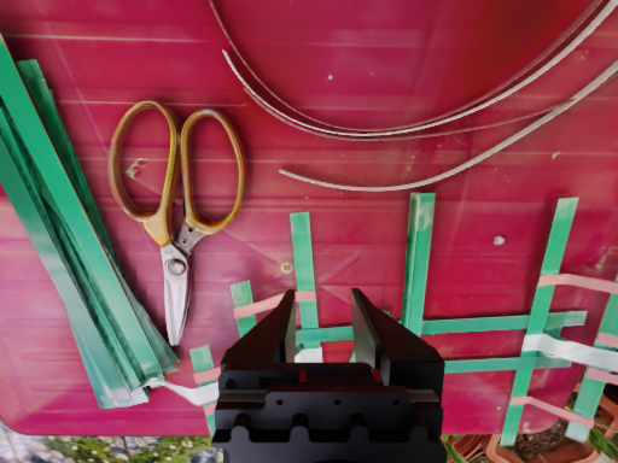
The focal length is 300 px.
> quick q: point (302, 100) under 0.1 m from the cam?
No
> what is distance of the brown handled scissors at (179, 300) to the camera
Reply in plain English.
Looking through the camera, the brown handled scissors at (179, 300) are about 0.271 m away.
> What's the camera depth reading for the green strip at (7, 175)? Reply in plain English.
The camera is separated from the green strip at (7, 175) by 0.220 m.
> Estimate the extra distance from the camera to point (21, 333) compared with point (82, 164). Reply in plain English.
The depth offset of point (21, 333) relative to point (82, 164) is 0.056 m.
